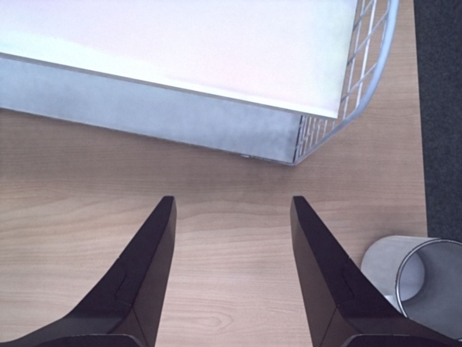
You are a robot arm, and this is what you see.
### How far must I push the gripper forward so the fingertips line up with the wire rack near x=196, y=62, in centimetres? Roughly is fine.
11

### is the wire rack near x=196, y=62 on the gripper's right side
no

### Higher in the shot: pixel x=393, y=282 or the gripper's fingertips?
the gripper's fingertips

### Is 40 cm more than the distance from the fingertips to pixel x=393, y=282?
yes

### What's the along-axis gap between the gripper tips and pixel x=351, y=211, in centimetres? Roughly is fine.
17

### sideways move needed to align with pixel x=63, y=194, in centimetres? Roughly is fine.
left 19

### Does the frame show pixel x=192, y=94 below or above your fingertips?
above

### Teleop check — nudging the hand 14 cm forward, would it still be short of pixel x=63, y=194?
yes

